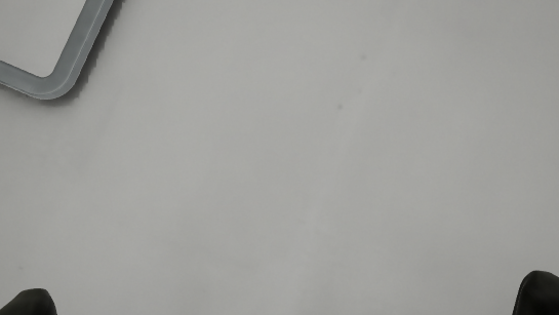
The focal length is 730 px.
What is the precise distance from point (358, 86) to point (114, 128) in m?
0.10

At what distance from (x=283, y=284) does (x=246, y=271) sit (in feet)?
0.05

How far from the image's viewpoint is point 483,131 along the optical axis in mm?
293

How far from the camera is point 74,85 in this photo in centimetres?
29.3

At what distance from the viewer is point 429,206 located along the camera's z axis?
0.29 meters

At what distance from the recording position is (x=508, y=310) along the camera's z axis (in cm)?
28.7

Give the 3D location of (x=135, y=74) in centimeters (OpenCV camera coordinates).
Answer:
(-5.8, -3.4, 29.4)

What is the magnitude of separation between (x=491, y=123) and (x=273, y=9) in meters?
0.10

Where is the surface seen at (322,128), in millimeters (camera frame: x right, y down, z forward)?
(17, -12, 293)

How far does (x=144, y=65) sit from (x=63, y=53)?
3.2 centimetres

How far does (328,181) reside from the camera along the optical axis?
0.954 feet

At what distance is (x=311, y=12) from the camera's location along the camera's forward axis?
0.974ft

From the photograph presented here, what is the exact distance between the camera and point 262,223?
0.29 meters

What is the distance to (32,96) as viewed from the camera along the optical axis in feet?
0.96

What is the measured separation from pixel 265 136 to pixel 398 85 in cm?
5.8

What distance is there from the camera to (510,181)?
29.2 centimetres

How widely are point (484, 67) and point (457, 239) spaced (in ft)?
0.23

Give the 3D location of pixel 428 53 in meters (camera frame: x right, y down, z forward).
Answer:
(0.061, -0.042, 0.296)
